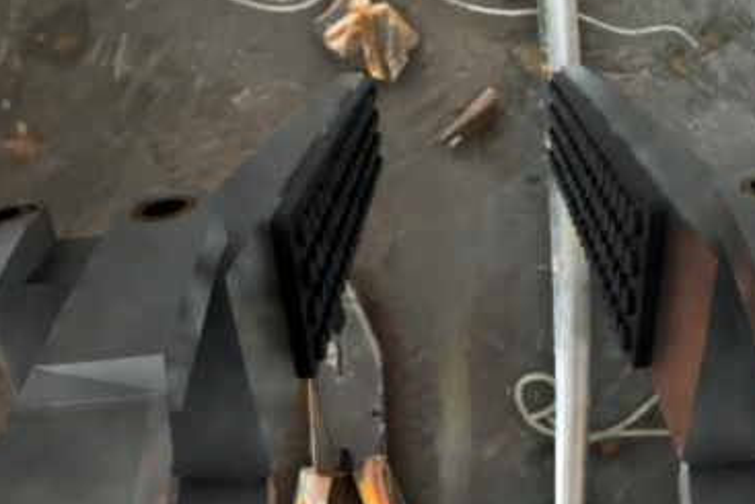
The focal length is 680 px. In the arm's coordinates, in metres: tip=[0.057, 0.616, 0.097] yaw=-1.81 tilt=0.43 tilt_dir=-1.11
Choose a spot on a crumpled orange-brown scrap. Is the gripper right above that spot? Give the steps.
Crumpled orange-brown scrap: at (354, 38)
Going straight down, the gripper lands at: (365, 130)
Gap right in the image ≈ -0.004 m
Gap up in the image ≈ 0.031 m
Image right, in the arm's axes = (cos(yaw), sin(yaw)) = (cos(-1.81), sin(-1.81)) = (-0.237, -0.972)
Image up, in the arm's axes = (-sin(yaw), cos(yaw)) = (0.972, -0.237)
Move = gap right × image right + gap up × image up = -0.004 × (-0.237, -0.972) + 0.031 × (0.972, -0.237) = (0.031, -0.003) m
Target = tip + move = (0.057, 0.616) + (0.031, -0.003) = (0.088, 0.613) m
Distance to move = √(0.031² + (-0.003)²) = 0.031 m
Lined up (within 0.02 m)? 0.031 ≥ 0.02, so no
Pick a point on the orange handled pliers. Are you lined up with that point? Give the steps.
Orange handled pliers: at (340, 414)
Going straight down, the gripper lands at: (365, 130)
Gap right in the image ≈ -0.018 m
Gap up in the image ≈ -0.099 m
Image right, in the arm's axes = (cos(yaw), sin(yaw)) = (cos(-1.81), sin(-1.81)) = (-0.237, -0.972)
Image up, in the arm's axes = (-sin(yaw), cos(yaw)) = (0.972, -0.237)
Move = gap right × image right + gap up × image up = -0.018 × (-0.237, -0.972) + (-0.099) × (0.972, -0.237) = (-0.092, 0.041) m
Target = tip + move = (0.057, 0.616) + (-0.092, 0.041) = (-0.035, 0.657) m
Distance to move = √((-0.092)² + 0.041²) = 0.101 m
Lined up (within 0.02 m)? 0.101 ≥ 0.02, so no
